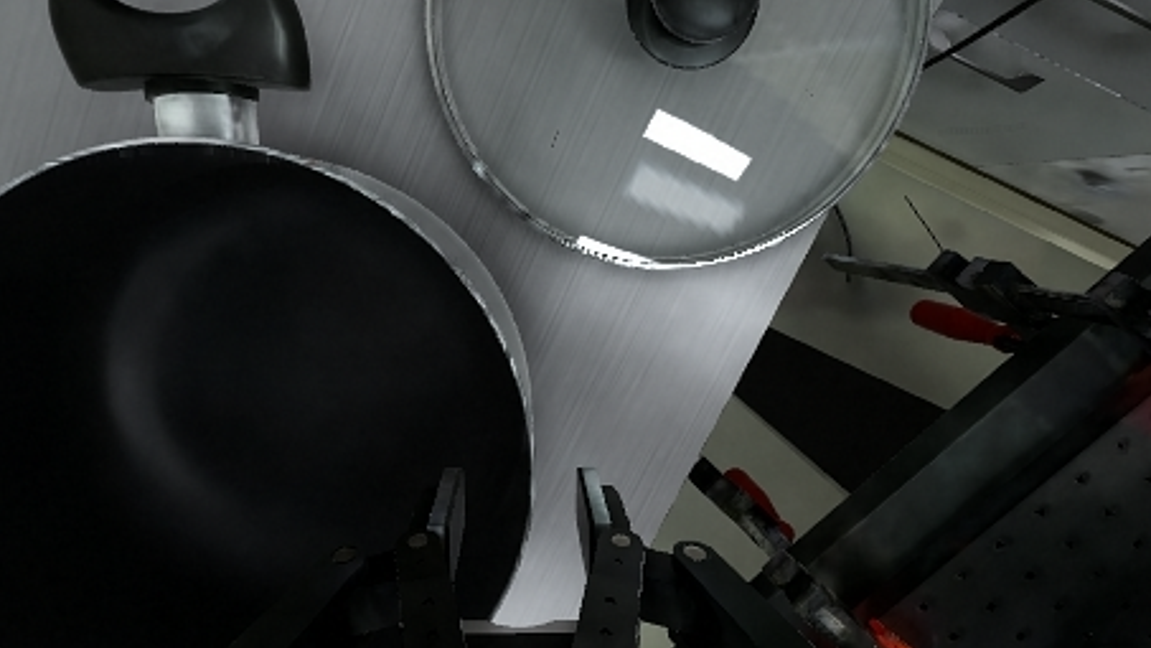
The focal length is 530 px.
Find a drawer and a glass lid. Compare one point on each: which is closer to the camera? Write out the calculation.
Drawer: at (1022, 113), depth ~ 80.7 cm
Glass lid: at (623, 123), depth ~ 25.0 cm
Depths: 25.0 < 80.7
Closer: glass lid
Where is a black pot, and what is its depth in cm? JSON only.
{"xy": [168, 382], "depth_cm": 30.0}
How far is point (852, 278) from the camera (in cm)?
121.4
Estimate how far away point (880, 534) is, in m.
0.29
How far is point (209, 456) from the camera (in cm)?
30.8
